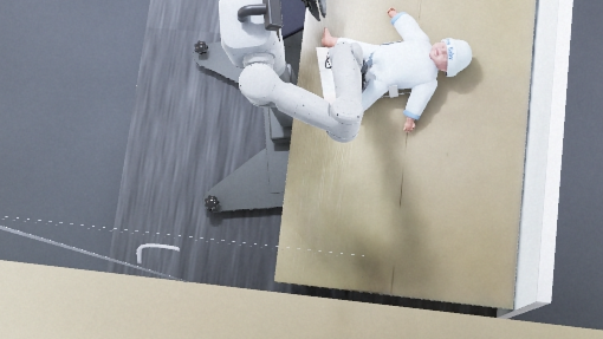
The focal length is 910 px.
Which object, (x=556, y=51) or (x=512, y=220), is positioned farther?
(x=512, y=220)

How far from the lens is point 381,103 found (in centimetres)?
323.3

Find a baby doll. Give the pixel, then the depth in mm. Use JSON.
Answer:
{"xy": [412, 54], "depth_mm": 3148}

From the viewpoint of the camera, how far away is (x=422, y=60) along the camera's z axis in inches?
123.70

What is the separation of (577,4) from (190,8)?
68.51 inches

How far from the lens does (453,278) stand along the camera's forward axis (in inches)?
121.39

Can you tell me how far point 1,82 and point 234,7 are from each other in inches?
74.50

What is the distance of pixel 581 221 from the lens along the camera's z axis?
3809 millimetres

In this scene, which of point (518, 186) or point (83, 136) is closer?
point (518, 186)

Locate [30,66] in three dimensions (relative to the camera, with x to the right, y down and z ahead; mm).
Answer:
(-1267, -480, 4265)

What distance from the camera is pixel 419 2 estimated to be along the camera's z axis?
3.288 metres

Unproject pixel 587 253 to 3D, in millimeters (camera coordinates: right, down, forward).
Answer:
(1189, 350, 3781)

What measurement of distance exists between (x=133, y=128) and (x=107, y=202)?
35.7 centimetres

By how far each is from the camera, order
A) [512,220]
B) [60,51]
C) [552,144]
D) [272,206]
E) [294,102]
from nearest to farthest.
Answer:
[552,144] < [294,102] < [512,220] < [272,206] < [60,51]

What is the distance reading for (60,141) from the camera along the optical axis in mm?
4173

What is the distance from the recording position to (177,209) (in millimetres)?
4040

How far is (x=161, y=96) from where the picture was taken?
4.154 meters

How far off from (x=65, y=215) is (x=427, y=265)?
1.797m
